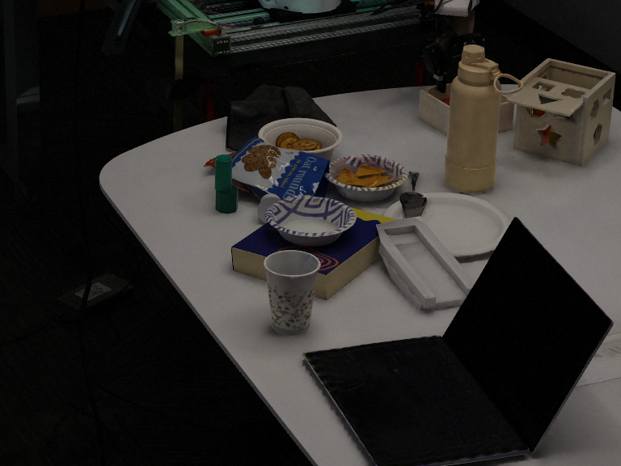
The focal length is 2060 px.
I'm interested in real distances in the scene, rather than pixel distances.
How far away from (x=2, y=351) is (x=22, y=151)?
2.279 feet

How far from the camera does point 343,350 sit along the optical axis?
3182 millimetres

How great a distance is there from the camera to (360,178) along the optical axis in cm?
371.5

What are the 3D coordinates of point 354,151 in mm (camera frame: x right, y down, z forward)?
(83, -153, 3869)

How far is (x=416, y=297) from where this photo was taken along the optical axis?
3337mm

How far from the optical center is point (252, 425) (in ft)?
14.35

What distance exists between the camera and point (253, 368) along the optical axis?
3.15 metres

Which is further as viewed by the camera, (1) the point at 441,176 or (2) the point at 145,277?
(2) the point at 145,277

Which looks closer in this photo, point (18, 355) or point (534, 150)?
point (534, 150)

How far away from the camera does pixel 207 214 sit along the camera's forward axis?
361.2cm

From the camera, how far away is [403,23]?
13.734ft

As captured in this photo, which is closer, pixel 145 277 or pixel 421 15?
pixel 421 15

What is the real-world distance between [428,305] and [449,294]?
55 millimetres

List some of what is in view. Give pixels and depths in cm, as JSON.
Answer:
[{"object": "tan water bottle", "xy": [474, 130], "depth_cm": 366.5}, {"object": "laptop", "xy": [411, 391], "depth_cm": 307.7}, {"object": "green cylinder", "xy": [221, 182], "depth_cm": 359.6}, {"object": "white container", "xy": [405, 242], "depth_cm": 347.3}, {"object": "patterned bowl", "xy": [306, 222], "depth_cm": 349.6}, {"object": "wooden shape sorter", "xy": [561, 82], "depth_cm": 386.3}]

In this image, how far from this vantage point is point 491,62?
11.958 feet

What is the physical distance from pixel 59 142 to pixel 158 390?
132.0 cm

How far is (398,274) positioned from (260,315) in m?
0.25

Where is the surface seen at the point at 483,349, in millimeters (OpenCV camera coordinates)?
(264, 178, 3135)
